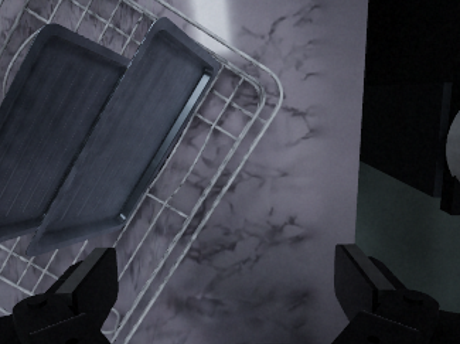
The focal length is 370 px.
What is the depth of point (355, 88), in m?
0.433
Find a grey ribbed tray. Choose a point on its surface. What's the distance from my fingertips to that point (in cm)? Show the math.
Where the fingertips would meet: pixel (225, 262), depth: about 15.0 cm
Grey ribbed tray: pixel (106, 169), depth: about 34.7 cm
Forward = object depth - fingertip depth = 34.7 - 15.0 = 19.7 cm
Right of the fingertips: about -10.9 cm
Down from the fingertips: about -3.2 cm
Straight-line distance = sqrt(forward^2 + right^2 + down^2) = sqrt(19.7^2 + (-10.9)^2 + (-3.2)^2) = 22.7 cm
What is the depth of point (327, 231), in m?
0.465
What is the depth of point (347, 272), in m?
0.128
